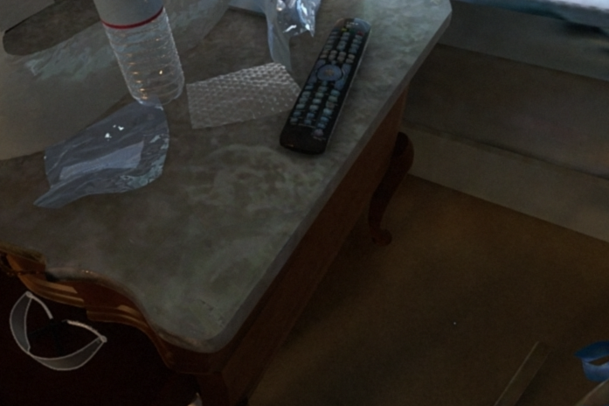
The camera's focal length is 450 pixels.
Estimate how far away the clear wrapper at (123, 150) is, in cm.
45.0
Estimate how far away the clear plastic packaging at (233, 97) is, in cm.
49.5
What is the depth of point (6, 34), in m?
0.635
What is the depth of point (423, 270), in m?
0.998
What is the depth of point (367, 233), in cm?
106.6
